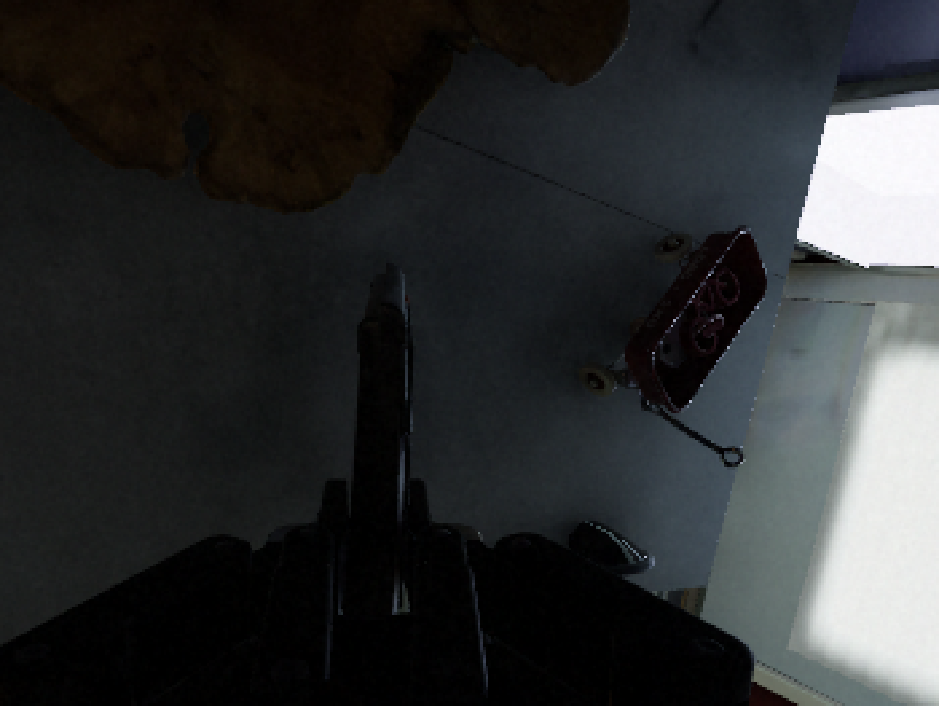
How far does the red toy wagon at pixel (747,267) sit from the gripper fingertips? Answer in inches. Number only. 11.3
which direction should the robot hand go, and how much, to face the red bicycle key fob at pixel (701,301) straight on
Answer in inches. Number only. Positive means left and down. (-6.7, -1.7)
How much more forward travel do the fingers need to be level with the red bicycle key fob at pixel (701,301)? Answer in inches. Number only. 6.8
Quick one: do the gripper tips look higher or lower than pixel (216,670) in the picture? higher
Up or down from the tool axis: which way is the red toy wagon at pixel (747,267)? up
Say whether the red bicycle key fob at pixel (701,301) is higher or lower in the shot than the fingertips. higher
